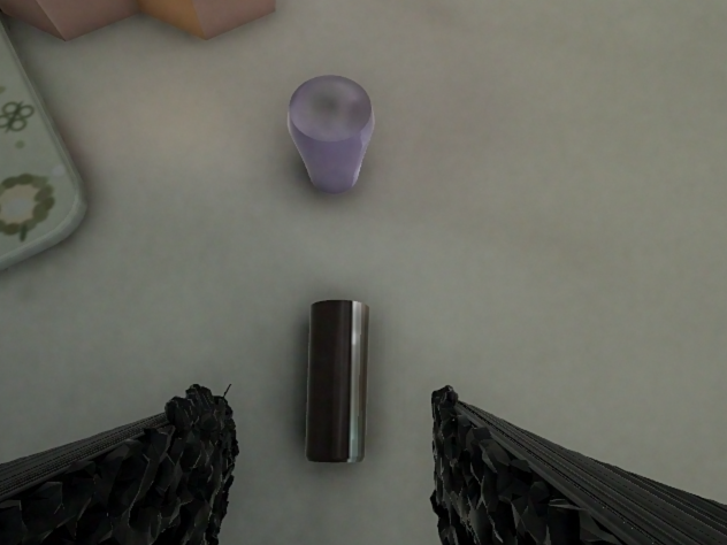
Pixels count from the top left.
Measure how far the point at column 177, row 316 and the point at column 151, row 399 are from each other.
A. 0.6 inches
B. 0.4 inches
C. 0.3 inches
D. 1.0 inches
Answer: D.
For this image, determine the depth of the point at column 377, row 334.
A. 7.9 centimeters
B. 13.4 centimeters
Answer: B.
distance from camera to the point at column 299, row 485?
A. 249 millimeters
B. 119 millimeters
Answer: B.
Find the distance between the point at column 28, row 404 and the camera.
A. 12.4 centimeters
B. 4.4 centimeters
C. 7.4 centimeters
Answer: A.
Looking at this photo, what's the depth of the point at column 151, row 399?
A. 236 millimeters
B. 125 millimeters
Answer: B.
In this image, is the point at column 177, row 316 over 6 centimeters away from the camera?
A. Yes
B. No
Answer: A.
